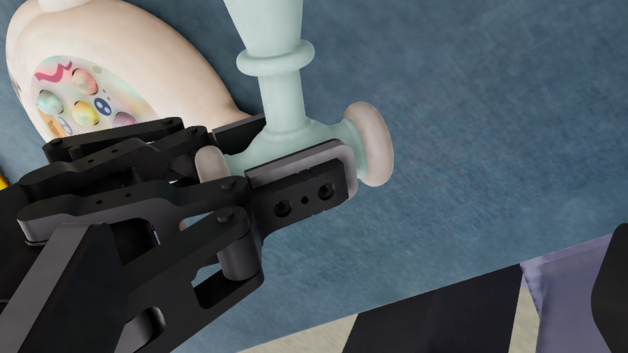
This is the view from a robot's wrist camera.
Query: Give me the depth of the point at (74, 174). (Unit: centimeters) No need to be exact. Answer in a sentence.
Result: Looking through the camera, the point at (74, 174) is about 19 cm away.
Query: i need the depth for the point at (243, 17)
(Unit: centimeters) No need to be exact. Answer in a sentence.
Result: The z-distance from the camera to the point at (243, 17) is 18 cm.
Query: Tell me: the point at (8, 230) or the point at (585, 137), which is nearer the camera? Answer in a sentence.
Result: In this photo, of the point at (8, 230) and the point at (585, 137), the one closer to the camera is the point at (8, 230).
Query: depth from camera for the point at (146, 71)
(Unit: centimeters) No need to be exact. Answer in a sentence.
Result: The estimated depth of the point at (146, 71) from the camera is 41 cm.
